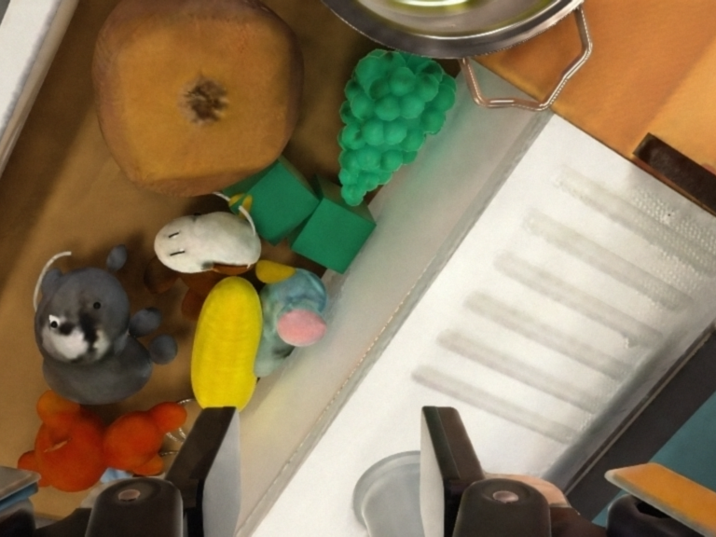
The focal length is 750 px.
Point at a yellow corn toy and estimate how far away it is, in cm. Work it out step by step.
Location: (231, 381)
Opposite edges: (194, 339), (258, 346)
Span in pixels = √((258 − 194)² + (346 − 339)²) = 64 px
True span ≈ 3.1 cm
Depth = focal length × true span / span in pixels = 750 × 3.1 / 64 = 36.3 cm
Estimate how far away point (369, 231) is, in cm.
34.2
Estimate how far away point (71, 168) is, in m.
0.322
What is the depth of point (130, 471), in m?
0.383
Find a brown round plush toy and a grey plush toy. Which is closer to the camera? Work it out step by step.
Brown round plush toy: pixel (218, 86), depth ≈ 26.1 cm
Grey plush toy: pixel (89, 346), depth ≈ 30.8 cm
Comparison: 26.1 < 30.8
Answer: brown round plush toy
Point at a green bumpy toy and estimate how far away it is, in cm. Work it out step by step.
Location: (377, 132)
Opposite edges: (344, 93), (417, 154)
Span in pixels = √((417 − 344)² + (154 − 93)²) = 95 px
True span ≈ 4.1 cm
Depth = focal length × true span / span in pixels = 750 × 4.1 / 95 = 32.4 cm
